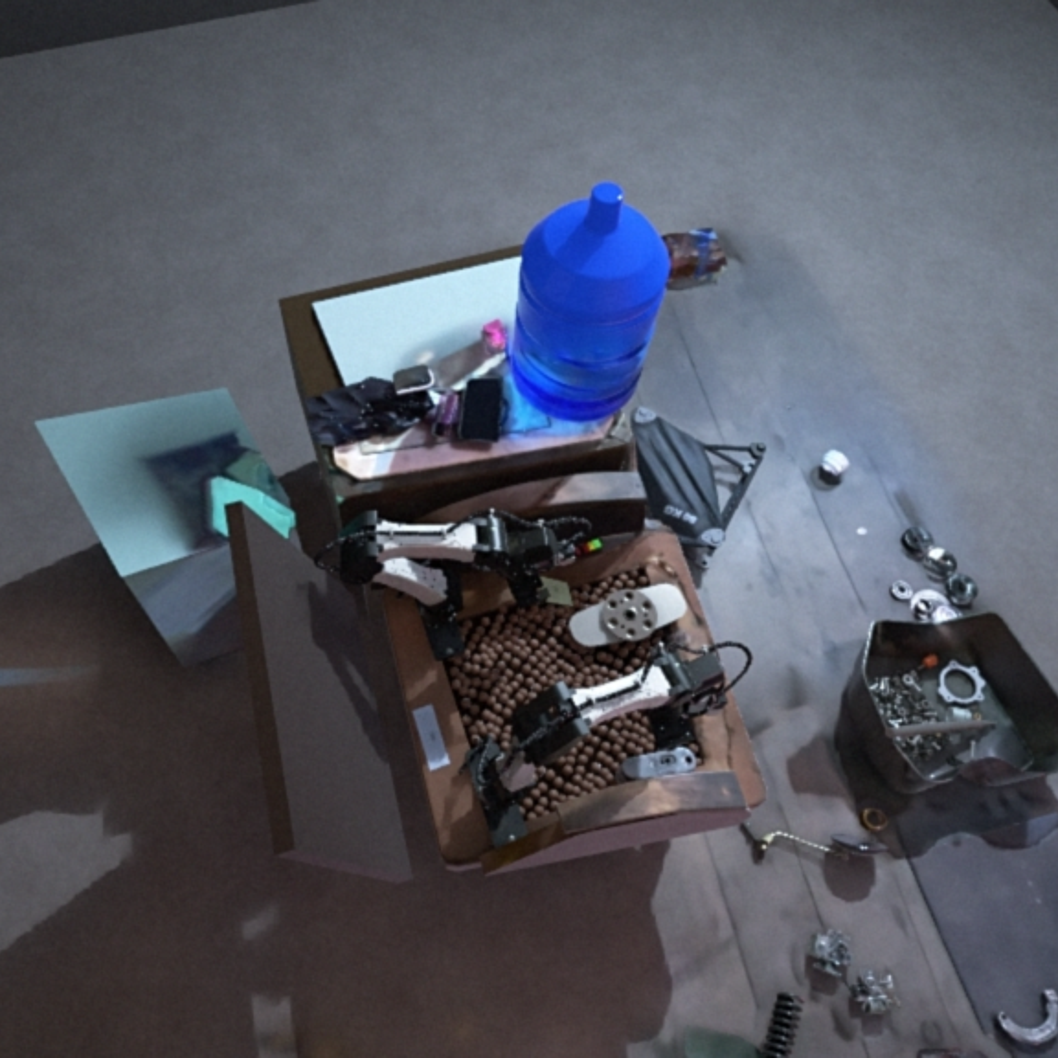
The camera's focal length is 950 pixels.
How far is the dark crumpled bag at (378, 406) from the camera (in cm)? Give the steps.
True size ≈ 25.9 cm
Edges: (308, 421), (431, 396)
Size in the image = sqrt((431 - 308)^2 + (421 - 396)^2) = 126 px
Distance from the camera = focal length * true size / size in the image = 950 * 25.9 / 126 = 195.3 cm
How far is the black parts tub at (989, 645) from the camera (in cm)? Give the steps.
True size ≈ 39.9 cm
Edges: (960, 617), (974, 782)
Size in the image = sqrt((974 - 960)^2 + (782 - 617)^2) = 166 px
Distance from the camera = focal length * true size / size in the image = 950 * 39.9 / 166 = 228.3 cm
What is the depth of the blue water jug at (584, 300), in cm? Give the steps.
True size ≈ 25.9 cm
Edges: (518, 285), (655, 317)
Size in the image = sqrt((655 - 518)^2 + (317 - 285)^2) = 141 px
Distance from the camera = focal length * true size / size in the image = 950 * 25.9 / 141 = 174.5 cm
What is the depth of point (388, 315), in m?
2.104
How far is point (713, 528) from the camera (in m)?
2.486
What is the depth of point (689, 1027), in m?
2.049
